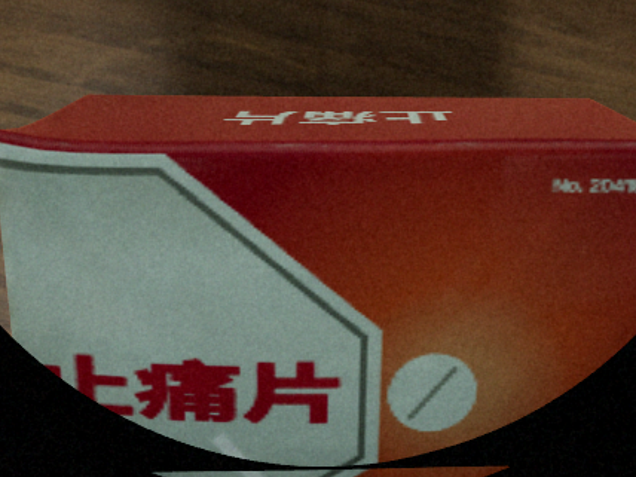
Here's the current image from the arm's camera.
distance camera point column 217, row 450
~8.4 centimetres
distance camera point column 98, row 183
~7.9 centimetres
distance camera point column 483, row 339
~8.0 centimetres
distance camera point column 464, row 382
~8.2 centimetres
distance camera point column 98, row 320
~8.2 centimetres
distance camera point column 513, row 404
~8.3 centimetres
